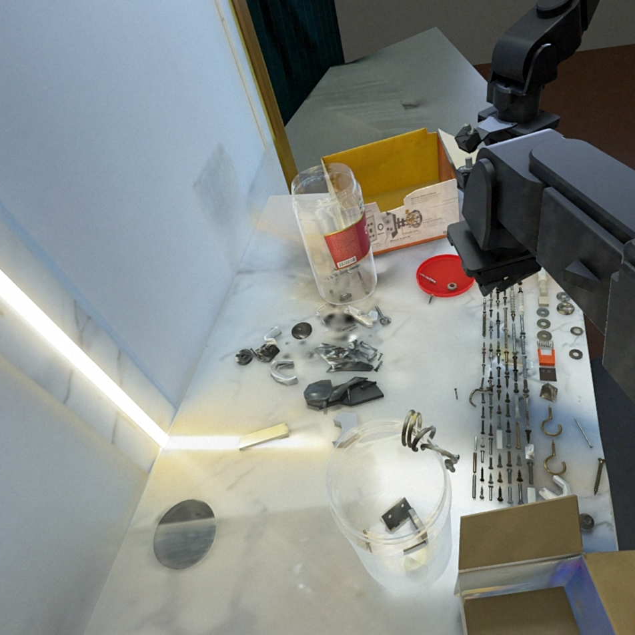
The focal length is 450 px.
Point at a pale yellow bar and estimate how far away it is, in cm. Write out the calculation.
Position in the image: (271, 433)
Endpoints: (238, 444), (287, 428)
Apparent size = sqrt((287 - 238)**2 + (444 - 428)**2) = 52 px
True size ~ 7.6 cm
Distance = focal length * true size / apparent size = 450 * 7.6 / 52 = 65.8 cm
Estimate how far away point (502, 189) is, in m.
0.371
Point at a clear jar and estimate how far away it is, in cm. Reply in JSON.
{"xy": [336, 223], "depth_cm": 68.3}
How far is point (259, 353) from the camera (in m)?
0.776
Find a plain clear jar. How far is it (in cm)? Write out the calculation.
Position in the image: (417, 557)
Endpoints: (329, 504), (451, 504)
Apparent size = 451 - 329 = 122 px
True size ~ 10.7 cm
Distance = focal length * true size / apparent size = 450 * 10.7 / 122 = 39.5 cm
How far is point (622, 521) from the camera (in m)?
0.924
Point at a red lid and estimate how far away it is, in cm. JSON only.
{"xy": [439, 269], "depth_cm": 82.7}
